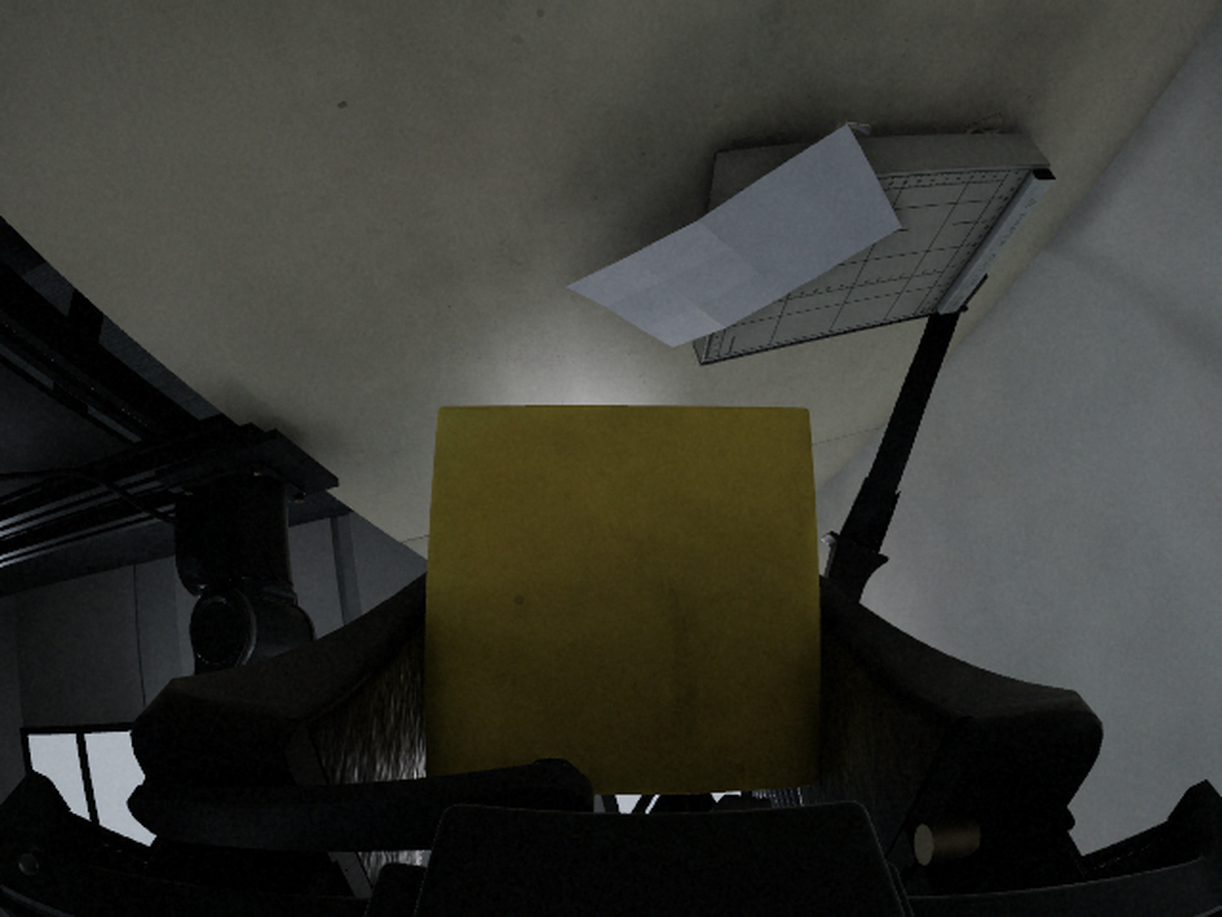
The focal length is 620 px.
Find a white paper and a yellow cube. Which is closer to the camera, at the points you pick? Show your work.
White paper: at (694, 287), depth ≈ 34.2 cm
Yellow cube: at (701, 577), depth ≈ 8.9 cm
Comparison: 8.9 < 34.2
Closer: yellow cube
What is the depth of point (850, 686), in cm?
7.6
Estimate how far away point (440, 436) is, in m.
0.095
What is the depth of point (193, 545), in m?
0.397
